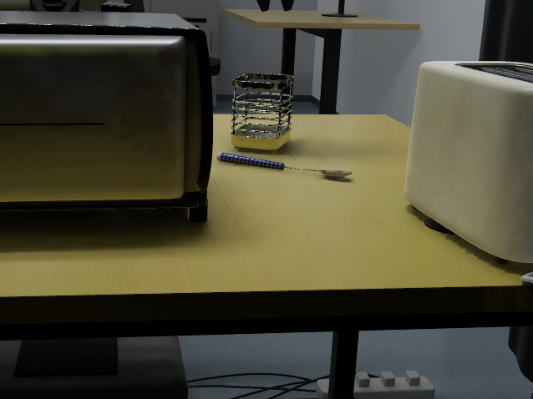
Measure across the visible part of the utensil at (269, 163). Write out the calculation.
True size ≈ 18.5 cm
Edges: (216, 156), (349, 175)
Size in pixels = √((349 - 216)² + (175 - 156)²) = 134 px
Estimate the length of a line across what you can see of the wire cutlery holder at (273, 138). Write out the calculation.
True size ≈ 8.8 cm
Edges: (233, 110), (290, 113)
Size in pixels = √((290 - 233)² + (113 - 110)²) = 57 px
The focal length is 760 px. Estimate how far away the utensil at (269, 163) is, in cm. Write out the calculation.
Depth = focal length · true size / size in pixels = 760 · 18.5 / 134 = 104.9 cm
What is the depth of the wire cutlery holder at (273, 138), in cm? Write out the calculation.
Depth = focal length · true size / size in pixels = 760 · 8.8 / 57 = 117.3 cm
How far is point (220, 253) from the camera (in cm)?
71.0
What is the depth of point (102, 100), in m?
0.71
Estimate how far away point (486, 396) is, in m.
1.80
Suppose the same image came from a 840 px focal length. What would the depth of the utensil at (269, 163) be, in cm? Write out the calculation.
Depth = focal length · true size / size in pixels = 840 · 18.5 / 134 = 116.0 cm
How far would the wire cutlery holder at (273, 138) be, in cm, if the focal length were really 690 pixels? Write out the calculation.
Depth = focal length · true size / size in pixels = 690 · 8.8 / 57 = 106.5 cm
